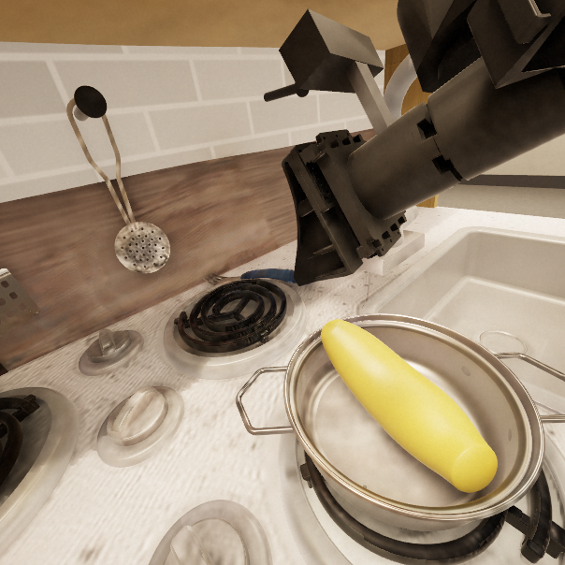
Of the hanging slotted turner at (3, 294) and the stove knob at (100, 353), the camera is closer to the hanging slotted turner.
Of the yellow banana at (427, 423) and the hanging strainer ladle at (136, 232), the camera is closer to the yellow banana.
Of pixel (133, 498) and pixel (231, 409), the camera is closer to pixel (133, 498).
Of pixel (557, 124) and pixel (186, 7), the camera is closer to pixel (557, 124).
Of pixel (543, 222) and pixel (152, 544), the camera is closer to pixel (152, 544).
The picture puts pixel (319, 2) at a depth of 20.7 cm.
The Euclidean distance from the hanging strainer ladle at (136, 232) to the stove knob at (100, 353) measures 11.0 cm.
